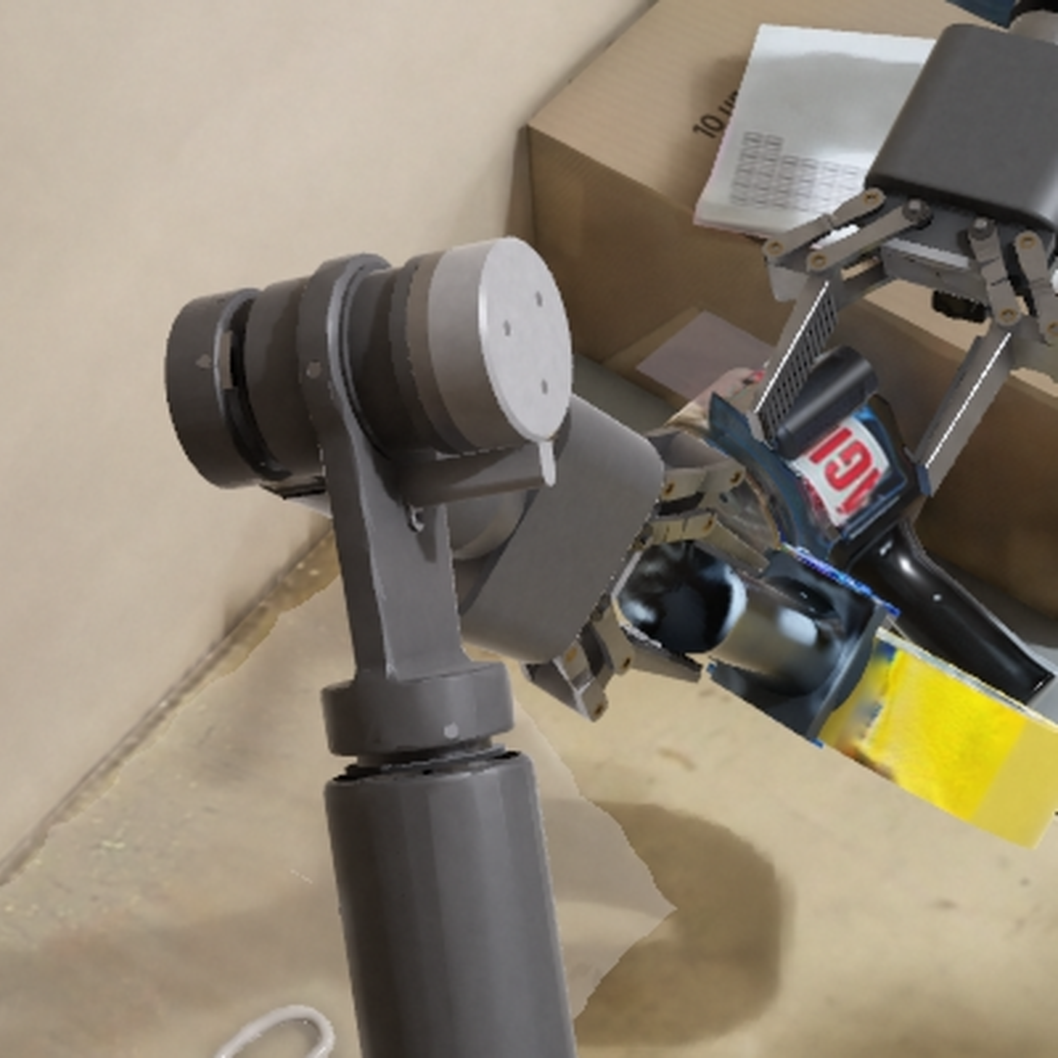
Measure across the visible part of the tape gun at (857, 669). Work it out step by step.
True span ≈ 6.2 cm
Endpoints: (812, 743), (896, 609)
Span in pixels = √((896 - 812)² + (743 - 609)²) = 158 px
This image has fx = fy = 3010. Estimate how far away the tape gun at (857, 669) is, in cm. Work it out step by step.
Distance from the camera = focal length × true span / span in pixels = 3010 × 6.2 / 158 = 118.1 cm
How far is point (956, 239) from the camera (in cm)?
120.4
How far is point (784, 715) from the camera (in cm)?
119.0
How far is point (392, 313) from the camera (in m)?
0.804
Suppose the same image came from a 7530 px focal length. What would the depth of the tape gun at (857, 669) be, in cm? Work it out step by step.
Distance from the camera = focal length × true span / span in pixels = 7530 × 6.2 / 158 = 295.5 cm
